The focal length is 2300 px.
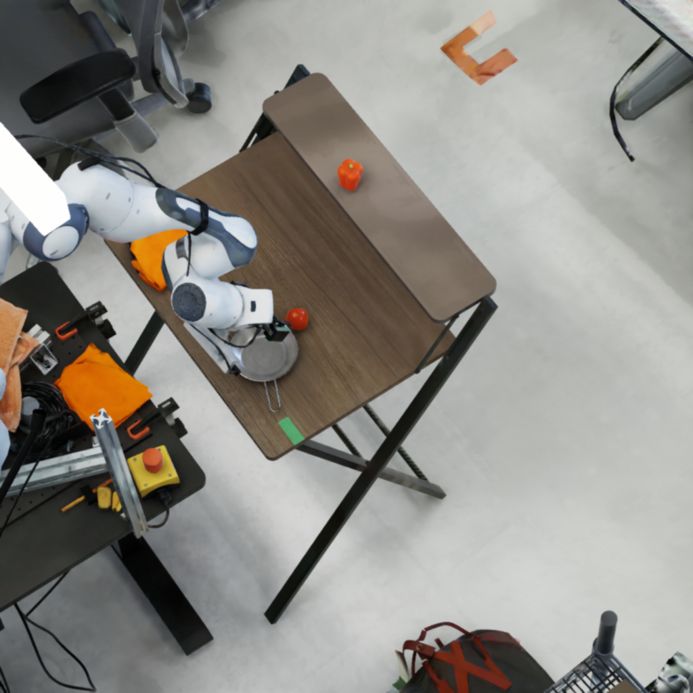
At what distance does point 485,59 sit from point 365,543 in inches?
52.96

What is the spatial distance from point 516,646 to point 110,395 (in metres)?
1.07

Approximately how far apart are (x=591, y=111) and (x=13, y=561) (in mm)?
2070

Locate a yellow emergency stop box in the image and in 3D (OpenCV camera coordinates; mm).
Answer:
[155,478], at (-357, 248, 4318)

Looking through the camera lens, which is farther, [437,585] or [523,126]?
[523,126]

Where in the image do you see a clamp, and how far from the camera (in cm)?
(138, 429), 440.4 cm

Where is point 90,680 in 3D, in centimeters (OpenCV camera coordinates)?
(-54.1, 70.6, 486.3)

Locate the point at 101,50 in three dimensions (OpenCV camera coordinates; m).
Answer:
(-0.549, -0.662, 5.148)

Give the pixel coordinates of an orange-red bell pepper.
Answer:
(350,173)

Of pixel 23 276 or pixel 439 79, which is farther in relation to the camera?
pixel 439 79

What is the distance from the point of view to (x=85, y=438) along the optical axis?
4.41 metres

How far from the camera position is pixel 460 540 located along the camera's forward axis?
5.12 m

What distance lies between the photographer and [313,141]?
463.3 cm

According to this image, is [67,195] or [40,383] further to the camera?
[40,383]

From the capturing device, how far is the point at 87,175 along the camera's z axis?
3.97 metres

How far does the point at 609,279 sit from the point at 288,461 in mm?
887

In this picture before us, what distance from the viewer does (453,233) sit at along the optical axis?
14.845 ft

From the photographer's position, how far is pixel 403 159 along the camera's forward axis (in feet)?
18.30

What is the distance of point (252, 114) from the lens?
5.65 meters

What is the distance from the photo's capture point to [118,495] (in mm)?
4167

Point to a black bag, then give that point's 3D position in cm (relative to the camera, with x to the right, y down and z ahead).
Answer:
[447,671], at (21.1, 67.7, 480.3)
